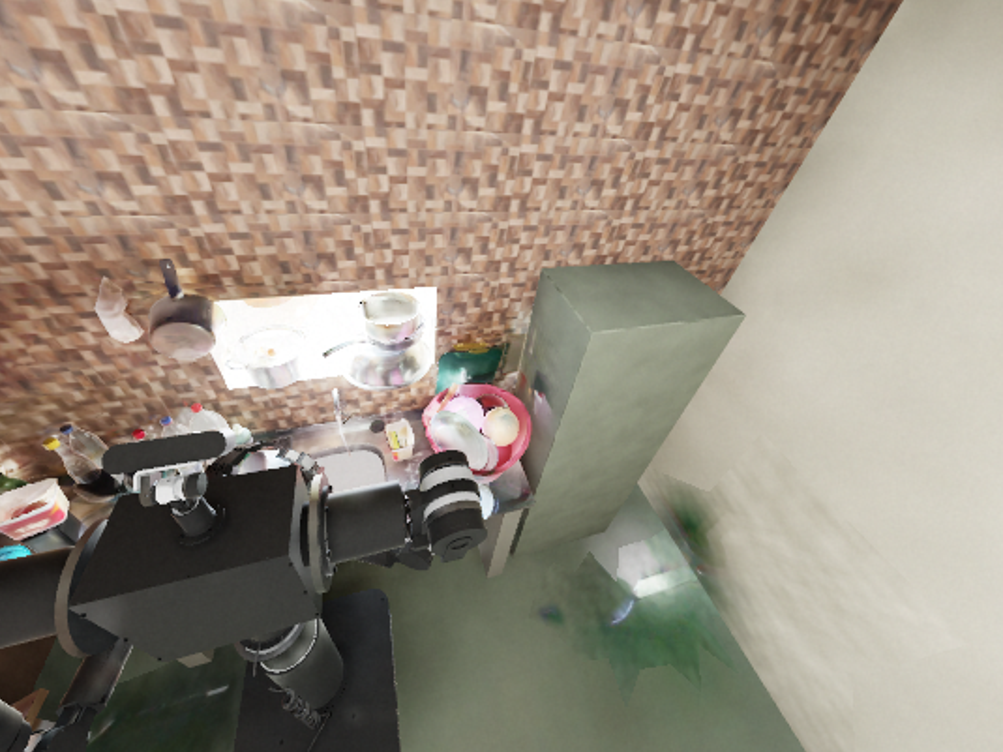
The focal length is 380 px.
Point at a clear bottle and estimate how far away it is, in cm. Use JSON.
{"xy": [72, 460], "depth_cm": 124.9}
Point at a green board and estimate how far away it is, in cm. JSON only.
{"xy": [475, 359], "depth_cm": 165.6}
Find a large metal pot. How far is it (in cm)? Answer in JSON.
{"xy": [285, 372], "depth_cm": 141.3}
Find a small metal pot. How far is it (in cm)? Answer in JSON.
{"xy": [400, 325], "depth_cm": 141.1}
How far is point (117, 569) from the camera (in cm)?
59.4
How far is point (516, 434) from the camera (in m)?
1.627
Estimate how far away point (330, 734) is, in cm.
131.7
